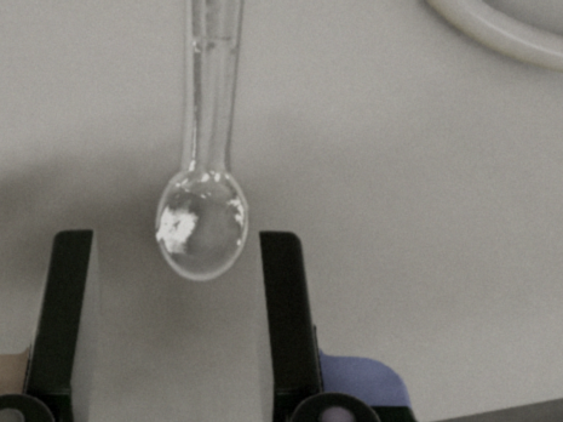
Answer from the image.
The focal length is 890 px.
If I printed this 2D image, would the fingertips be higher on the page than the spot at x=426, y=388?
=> Yes.
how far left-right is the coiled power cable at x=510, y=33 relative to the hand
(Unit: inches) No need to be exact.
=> 3 inches to the right.
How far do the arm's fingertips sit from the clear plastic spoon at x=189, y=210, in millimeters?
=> 99 millimeters.
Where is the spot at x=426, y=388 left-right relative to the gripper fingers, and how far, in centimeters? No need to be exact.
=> 8 centimeters to the right.
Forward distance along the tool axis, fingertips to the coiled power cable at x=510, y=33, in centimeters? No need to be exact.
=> 7 centimeters.
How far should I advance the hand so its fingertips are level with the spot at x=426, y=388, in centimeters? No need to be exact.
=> 8 centimeters.
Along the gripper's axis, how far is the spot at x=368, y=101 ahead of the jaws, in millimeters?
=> 85 millimeters.
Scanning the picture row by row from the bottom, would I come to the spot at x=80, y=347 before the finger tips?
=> Yes.
